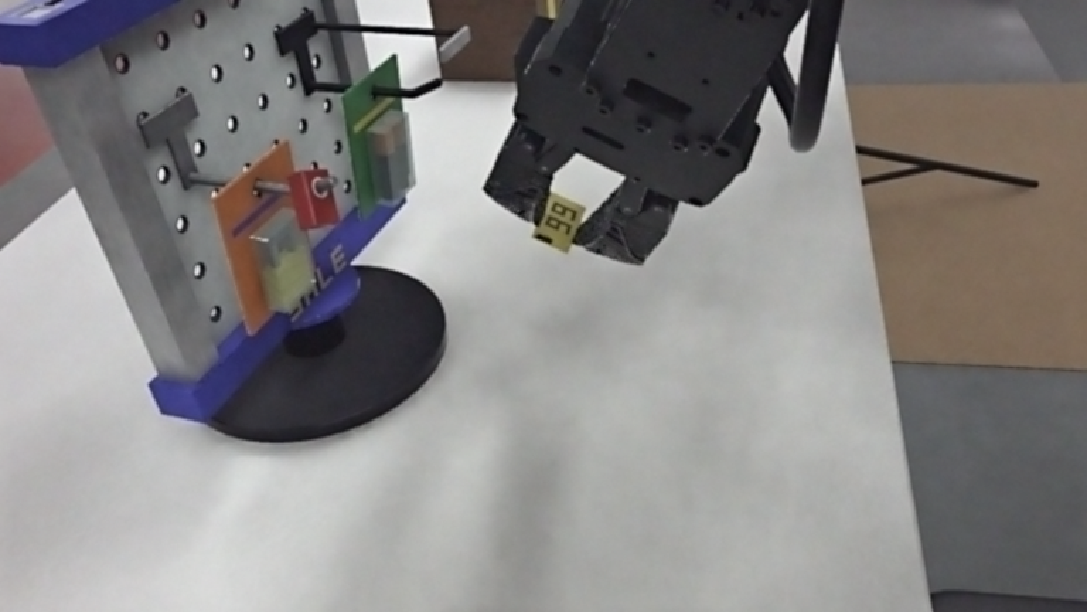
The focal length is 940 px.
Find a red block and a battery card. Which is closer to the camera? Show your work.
Red block: at (321, 214), depth ≈ 39.1 cm
Battery card: at (380, 148), depth ≈ 48.1 cm
Depths: 39.1 < 48.1
Answer: red block
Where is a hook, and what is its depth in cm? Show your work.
Pixel: (166, 123)
Edges: (161, 106), (202, 185)
Apparent span = √((202 − 161)² + (185 − 106)²) = 89 px
Physical span ≈ 3.7 cm
Distance from the camera = focal length × physical span / apparent span = 940 × 3.7 / 89 = 39.1 cm
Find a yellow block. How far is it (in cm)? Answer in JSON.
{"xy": [569, 218], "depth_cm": 47.3}
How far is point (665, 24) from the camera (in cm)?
23.2
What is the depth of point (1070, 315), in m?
1.707
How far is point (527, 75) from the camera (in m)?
0.309
